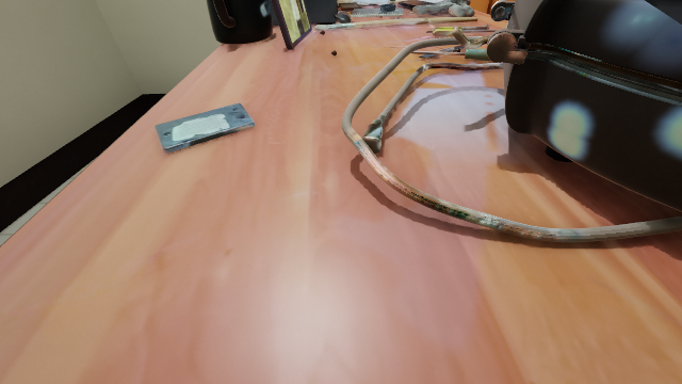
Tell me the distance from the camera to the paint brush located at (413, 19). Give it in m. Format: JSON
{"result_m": 0.590}
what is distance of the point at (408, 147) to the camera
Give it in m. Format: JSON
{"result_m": 0.232}
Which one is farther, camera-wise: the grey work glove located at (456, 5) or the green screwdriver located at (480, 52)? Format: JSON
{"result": "grey work glove"}
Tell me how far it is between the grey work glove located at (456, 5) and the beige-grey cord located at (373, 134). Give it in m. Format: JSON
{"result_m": 0.618}
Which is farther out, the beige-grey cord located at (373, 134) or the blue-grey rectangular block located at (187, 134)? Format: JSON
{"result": "blue-grey rectangular block"}
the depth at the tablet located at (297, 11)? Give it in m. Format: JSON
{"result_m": 0.518}
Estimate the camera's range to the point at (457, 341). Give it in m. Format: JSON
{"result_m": 0.117}
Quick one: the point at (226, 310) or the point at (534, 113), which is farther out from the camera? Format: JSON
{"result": "point at (534, 113)"}
